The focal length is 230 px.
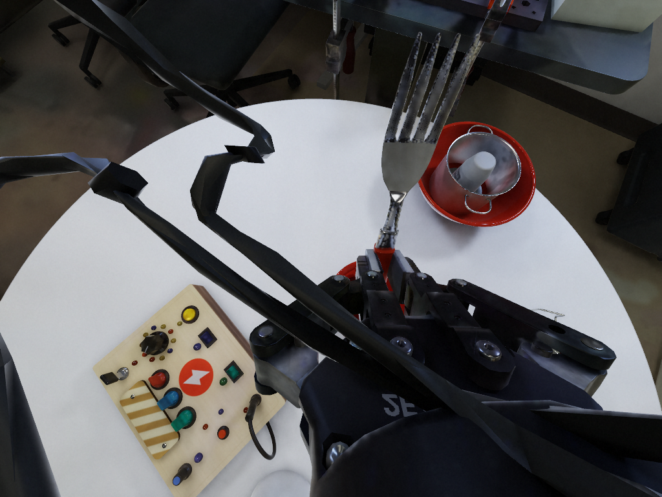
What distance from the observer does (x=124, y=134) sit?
127.3cm

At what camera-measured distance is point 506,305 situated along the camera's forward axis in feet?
0.337

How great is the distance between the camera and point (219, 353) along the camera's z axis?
0.290 meters

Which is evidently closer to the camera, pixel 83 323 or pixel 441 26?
pixel 441 26

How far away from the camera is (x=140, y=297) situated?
0.338m

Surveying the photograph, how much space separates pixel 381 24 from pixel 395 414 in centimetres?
45.0

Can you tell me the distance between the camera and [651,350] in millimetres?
992

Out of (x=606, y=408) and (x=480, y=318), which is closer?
(x=480, y=318)

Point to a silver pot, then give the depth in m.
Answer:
(503,155), 0.321 m

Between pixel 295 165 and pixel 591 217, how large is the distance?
152.7 cm

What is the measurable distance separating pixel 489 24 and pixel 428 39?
79mm

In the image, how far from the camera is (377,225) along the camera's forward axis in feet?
1.183

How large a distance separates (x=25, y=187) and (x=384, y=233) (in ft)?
6.361

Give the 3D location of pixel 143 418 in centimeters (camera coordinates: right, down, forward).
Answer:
(-21.6, 19.6, 27.1)

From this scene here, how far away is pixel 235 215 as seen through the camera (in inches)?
14.46

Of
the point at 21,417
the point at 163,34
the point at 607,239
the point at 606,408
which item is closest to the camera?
the point at 21,417

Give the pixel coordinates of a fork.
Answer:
(405, 172)

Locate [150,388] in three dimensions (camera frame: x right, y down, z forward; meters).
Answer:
(-0.217, 0.168, 0.281)

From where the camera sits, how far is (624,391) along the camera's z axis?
302 mm

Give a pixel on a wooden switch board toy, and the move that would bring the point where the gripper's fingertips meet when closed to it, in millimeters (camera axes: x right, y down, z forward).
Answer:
(182, 412), offset (-207, 179, 99)
